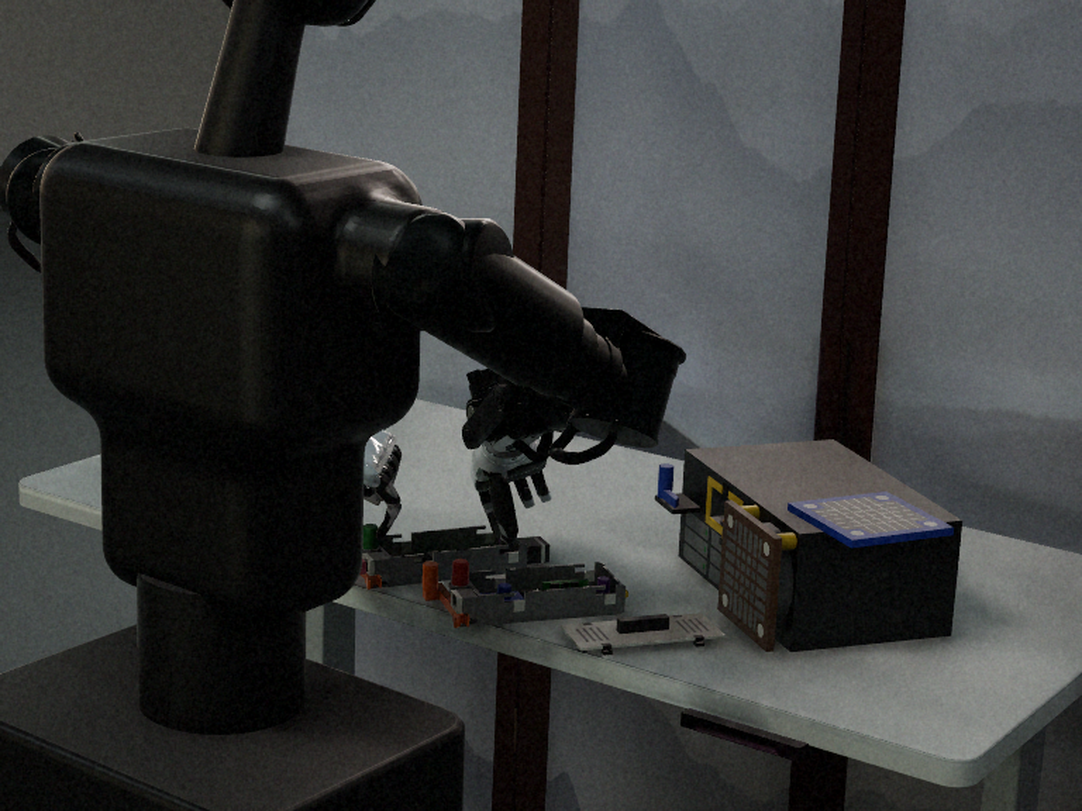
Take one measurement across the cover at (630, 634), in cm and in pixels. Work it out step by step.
True size: about 15.3 cm
Opposite edges: (570, 640), (717, 627)
Apparent size = sqrt((717 - 570)^2 + (640 - 627)^2) = 148 px
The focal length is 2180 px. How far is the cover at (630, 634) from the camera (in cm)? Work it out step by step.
Distance = focal length * true size / apparent size = 2180 * 15.3 / 148 = 225.4 cm
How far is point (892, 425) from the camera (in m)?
2.59
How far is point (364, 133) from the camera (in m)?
3.08
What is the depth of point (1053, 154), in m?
2.41
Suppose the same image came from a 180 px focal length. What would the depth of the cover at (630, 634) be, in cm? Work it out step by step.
Distance = focal length * true size / apparent size = 180 * 15.3 / 148 = 18.6 cm
